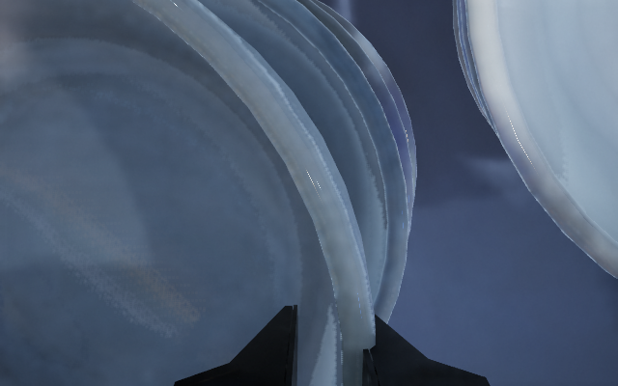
[INFO] range to the surface at (532, 93) (cm): 10
[INFO] farther one between the surface at (447, 332) and the surface at (523, 124): surface at (447, 332)
[INFO] deeper of the surface at (279, 281) and the surface at (335, 309): surface at (279, 281)
[INFO] lens-to-surface at (94, 228) distance (cm): 13
[INFO] the surface at (400, 124) depth value (cm): 14
